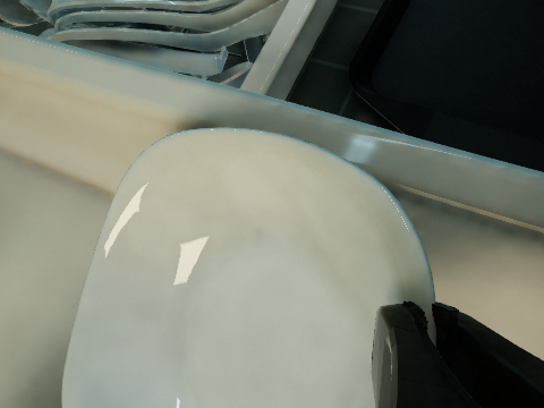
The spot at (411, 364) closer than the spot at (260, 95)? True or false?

True.

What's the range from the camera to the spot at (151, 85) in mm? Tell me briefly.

About 201 mm from the camera.

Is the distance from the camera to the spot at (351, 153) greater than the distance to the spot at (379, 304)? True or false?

True.

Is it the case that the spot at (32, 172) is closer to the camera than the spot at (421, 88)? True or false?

False.

